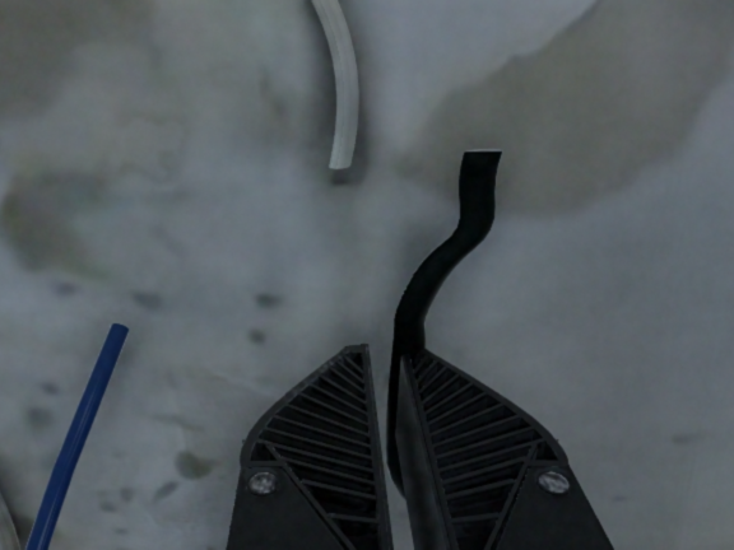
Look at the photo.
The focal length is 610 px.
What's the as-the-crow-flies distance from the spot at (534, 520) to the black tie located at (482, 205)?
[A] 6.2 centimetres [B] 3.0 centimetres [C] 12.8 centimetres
A
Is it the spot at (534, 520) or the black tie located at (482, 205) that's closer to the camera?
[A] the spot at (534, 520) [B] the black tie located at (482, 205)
A
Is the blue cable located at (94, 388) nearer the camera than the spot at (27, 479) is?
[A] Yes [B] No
A
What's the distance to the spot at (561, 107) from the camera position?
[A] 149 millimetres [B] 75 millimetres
A
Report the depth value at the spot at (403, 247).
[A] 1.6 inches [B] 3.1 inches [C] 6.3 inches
C
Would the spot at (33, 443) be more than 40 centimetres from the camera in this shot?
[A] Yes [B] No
B
